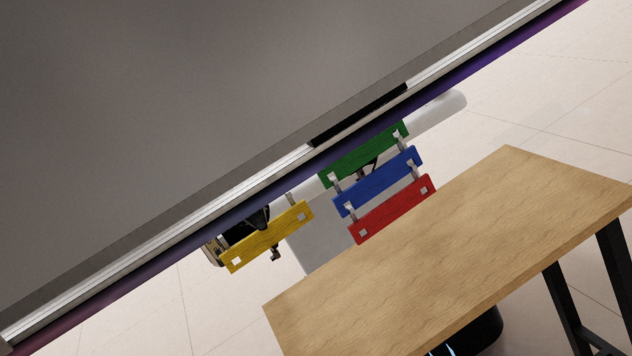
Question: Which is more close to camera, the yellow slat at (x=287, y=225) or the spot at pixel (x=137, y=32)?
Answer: spot at pixel (x=137, y=32)

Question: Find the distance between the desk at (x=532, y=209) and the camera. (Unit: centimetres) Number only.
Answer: 97.4

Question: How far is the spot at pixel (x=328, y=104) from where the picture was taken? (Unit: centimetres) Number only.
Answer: 70.2

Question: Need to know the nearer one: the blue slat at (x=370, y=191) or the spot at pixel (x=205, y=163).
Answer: spot at pixel (x=205, y=163)

